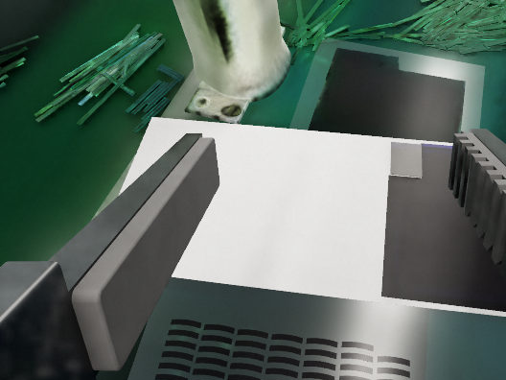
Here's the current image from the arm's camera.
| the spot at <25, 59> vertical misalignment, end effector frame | Down: 17 mm. |
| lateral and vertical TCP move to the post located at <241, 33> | Left: 53 mm and up: 9 mm. |
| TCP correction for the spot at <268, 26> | Left: 39 mm and up: 11 mm. |
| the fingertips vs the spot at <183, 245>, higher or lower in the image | Higher. |
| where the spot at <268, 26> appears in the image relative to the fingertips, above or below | Above. |
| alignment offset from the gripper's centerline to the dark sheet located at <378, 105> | Right: 34 mm and down: 39 mm. |
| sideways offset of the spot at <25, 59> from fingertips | Left: 238 mm. |
